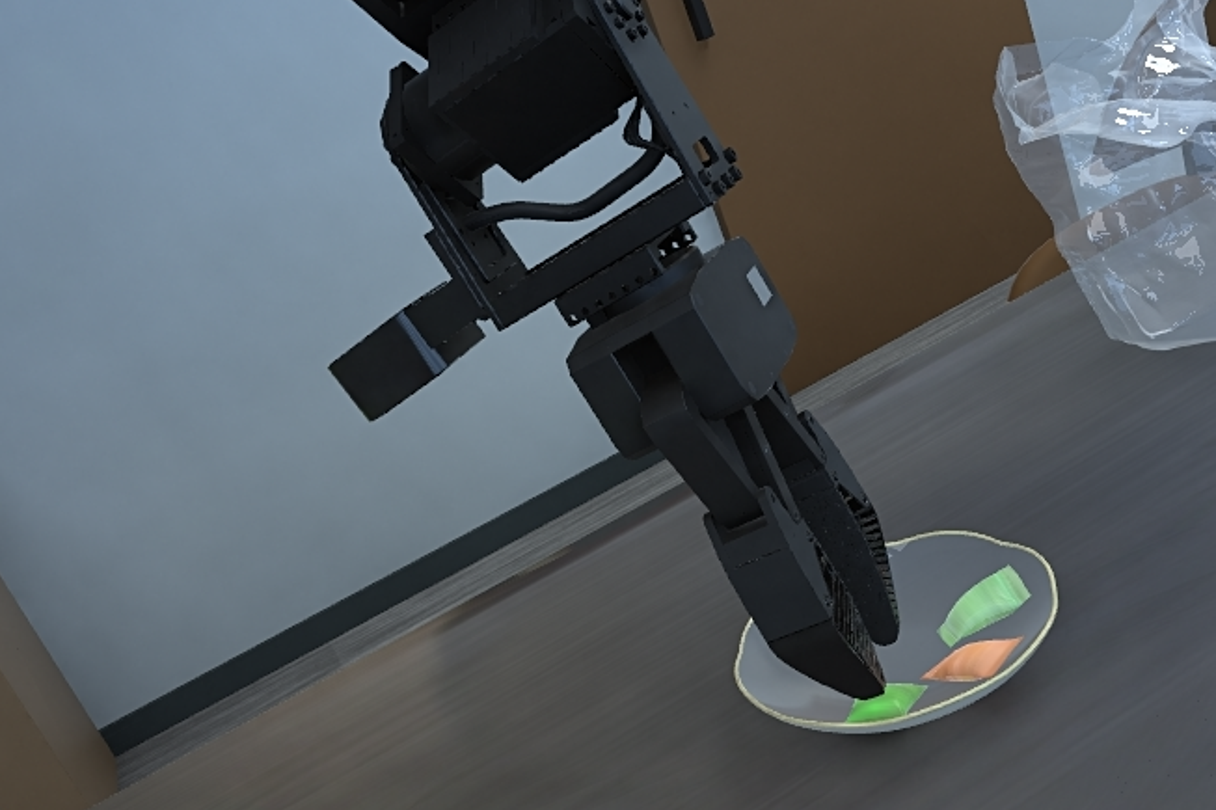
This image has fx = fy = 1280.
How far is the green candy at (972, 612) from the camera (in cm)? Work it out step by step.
Physical size ≈ 4.6 cm
Edges: (940, 634), (1020, 581)
Apparent size = √((1020 − 940)² + (634 − 581)²) = 96 px
Distance from the camera = focal length × physical size / apparent size = 1280 × 4.6 / 96 = 61.3 cm
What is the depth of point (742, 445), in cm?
46.0
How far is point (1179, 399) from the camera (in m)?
0.76
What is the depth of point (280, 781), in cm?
74.4
